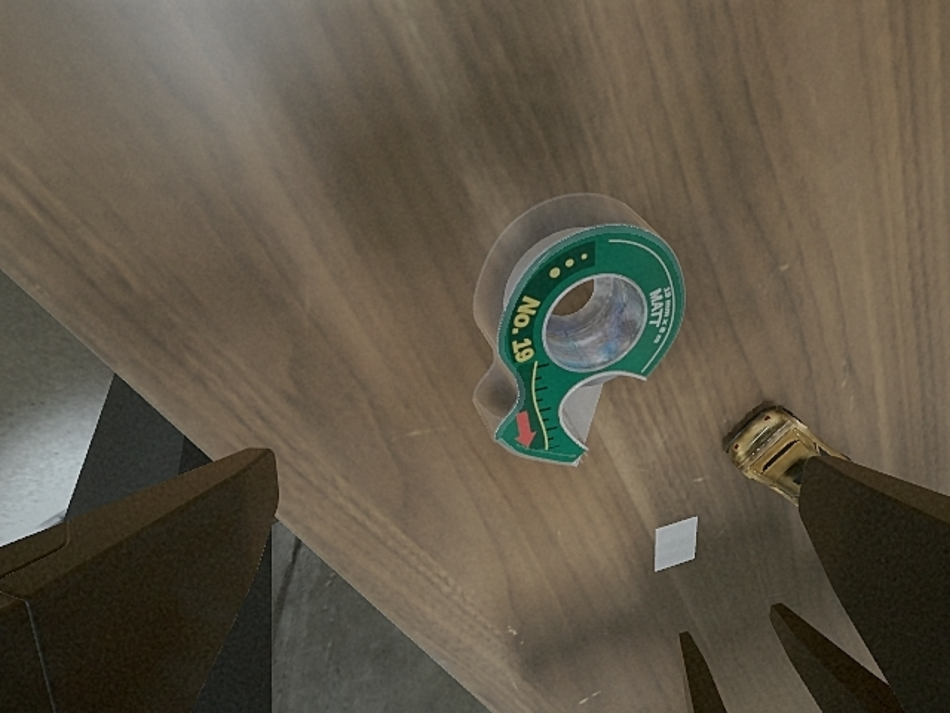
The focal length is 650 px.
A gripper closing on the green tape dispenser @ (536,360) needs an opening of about 0.075 metres.
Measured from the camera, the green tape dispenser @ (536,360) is 0.182 metres away.
